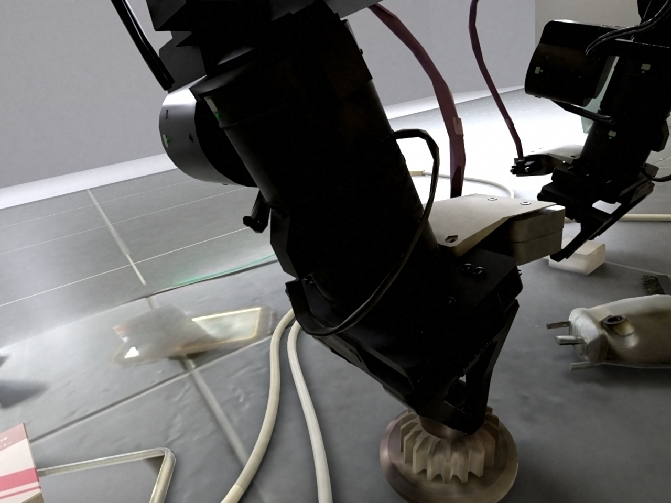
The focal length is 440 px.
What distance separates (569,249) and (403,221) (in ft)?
1.213

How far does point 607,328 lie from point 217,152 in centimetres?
30.1

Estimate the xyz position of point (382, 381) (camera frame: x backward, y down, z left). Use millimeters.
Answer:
(-180, 54, -20)

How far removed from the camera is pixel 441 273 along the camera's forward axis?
18.6 cm

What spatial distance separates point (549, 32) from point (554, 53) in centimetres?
2.1

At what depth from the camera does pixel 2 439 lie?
33.3 centimetres

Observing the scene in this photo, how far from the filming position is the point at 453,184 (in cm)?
25.2

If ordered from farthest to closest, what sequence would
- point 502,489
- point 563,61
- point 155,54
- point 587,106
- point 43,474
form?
point 587,106
point 563,61
point 43,474
point 502,489
point 155,54

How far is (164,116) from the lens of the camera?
0.218 m

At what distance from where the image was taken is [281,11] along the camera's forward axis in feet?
0.497

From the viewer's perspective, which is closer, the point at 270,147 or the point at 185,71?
the point at 270,147

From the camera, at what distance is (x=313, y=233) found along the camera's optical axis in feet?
0.526

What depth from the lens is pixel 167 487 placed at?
302mm

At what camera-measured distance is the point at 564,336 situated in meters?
0.337

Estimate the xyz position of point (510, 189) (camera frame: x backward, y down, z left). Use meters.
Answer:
(-0.816, -0.116, -0.327)

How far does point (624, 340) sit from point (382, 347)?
0.243 meters

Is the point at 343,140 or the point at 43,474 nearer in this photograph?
the point at 343,140
